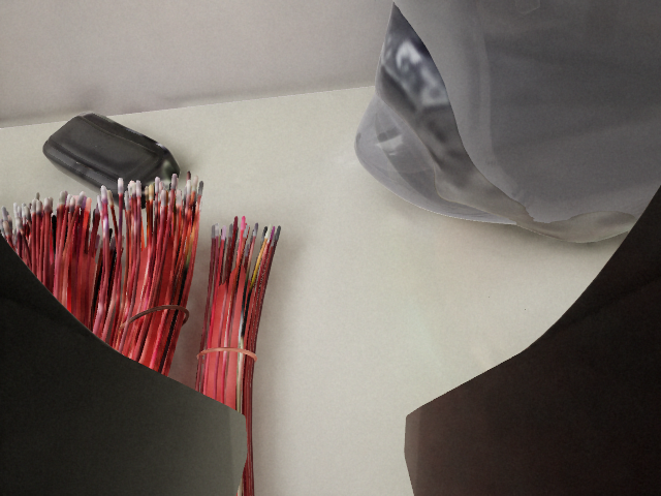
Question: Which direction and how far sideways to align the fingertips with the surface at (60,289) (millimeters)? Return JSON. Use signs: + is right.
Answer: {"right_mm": -118}

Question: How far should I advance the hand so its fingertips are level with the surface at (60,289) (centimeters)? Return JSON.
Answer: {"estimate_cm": 8.0}

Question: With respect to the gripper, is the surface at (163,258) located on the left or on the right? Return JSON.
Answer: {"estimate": "left"}

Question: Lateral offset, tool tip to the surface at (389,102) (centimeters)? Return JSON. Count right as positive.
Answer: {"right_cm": 3.2}

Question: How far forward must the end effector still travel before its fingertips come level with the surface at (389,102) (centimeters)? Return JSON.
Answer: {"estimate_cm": 12.8}

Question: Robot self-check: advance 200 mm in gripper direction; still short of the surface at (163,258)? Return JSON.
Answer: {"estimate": false}

